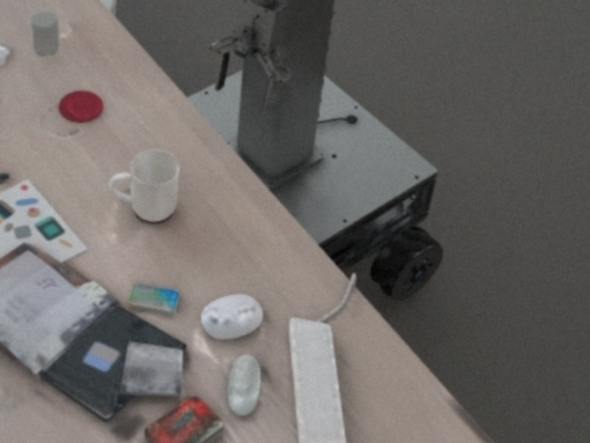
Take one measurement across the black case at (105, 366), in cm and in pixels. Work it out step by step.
True size ≈ 18.6 cm
Endpoints: (71, 399), (151, 324)
Size in pixels = sqrt((151 - 71)^2 + (399 - 324)^2) = 110 px
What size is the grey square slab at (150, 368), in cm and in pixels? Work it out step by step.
True size ≈ 9.3 cm
Endpoints: (123, 367), (181, 371)
Size in pixels = sqrt((181 - 123)^2 + (371 - 367)^2) = 58 px
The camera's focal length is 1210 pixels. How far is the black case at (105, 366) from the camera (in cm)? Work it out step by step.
Depth = focal length * true size / size in pixels = 1210 * 18.6 / 110 = 204.6 cm
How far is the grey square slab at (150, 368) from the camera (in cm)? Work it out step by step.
Depth = focal length * true size / size in pixels = 1210 * 9.3 / 58 = 194.0 cm
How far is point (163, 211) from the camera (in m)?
2.17
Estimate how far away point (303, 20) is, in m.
2.55
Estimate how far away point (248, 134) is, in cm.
285.0
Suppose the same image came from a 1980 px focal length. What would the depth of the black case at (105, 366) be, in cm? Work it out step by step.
Depth = focal length * true size / size in pixels = 1980 * 18.6 / 110 = 334.8 cm
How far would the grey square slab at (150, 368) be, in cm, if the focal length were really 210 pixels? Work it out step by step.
Depth = focal length * true size / size in pixels = 210 * 9.3 / 58 = 33.7 cm
